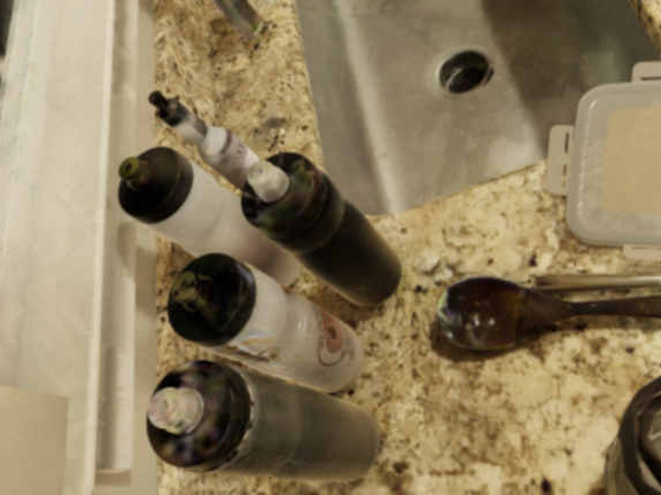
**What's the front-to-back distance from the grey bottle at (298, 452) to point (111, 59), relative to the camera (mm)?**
211 millimetres

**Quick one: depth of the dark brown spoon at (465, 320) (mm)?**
522 millimetres

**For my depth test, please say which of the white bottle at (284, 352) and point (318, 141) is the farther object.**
Point (318, 141)

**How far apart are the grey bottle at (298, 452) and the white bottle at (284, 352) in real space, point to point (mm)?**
77 millimetres

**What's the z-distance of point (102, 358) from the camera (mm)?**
461 millimetres

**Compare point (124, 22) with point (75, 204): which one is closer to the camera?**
Point (75, 204)

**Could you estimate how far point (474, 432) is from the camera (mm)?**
492 millimetres

